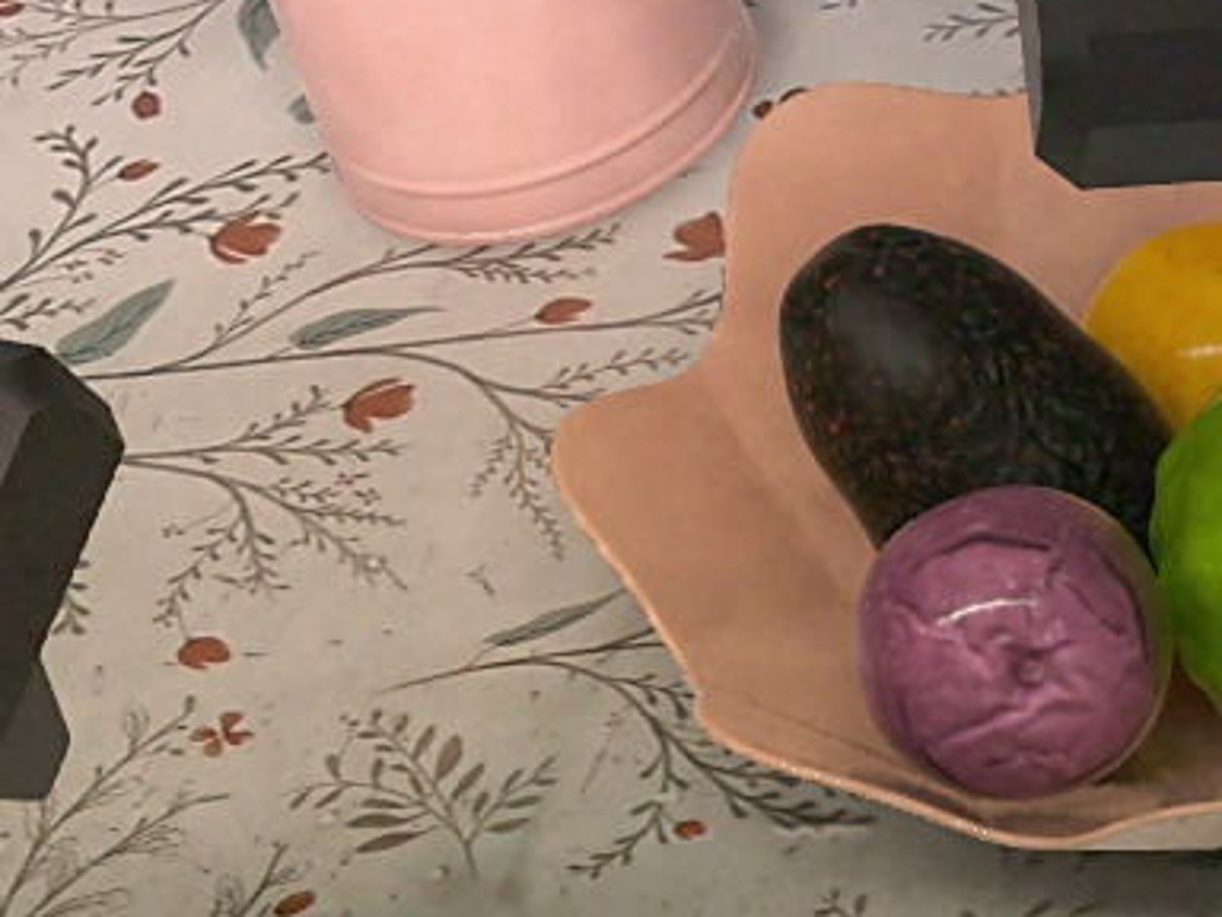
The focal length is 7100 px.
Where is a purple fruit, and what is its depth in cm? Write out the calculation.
Position in the image: (1026, 606)
Opposite edges: (852, 643), (1170, 643)
Size in the image = 1170 - 852 = 318 px
Physical size: about 5.3 cm
Distance = focal length * physical size / size in the image = 7100 * 5.3 / 318 = 118.3 cm
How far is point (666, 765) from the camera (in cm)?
131.1
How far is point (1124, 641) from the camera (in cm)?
118.9
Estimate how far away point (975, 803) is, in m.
1.223
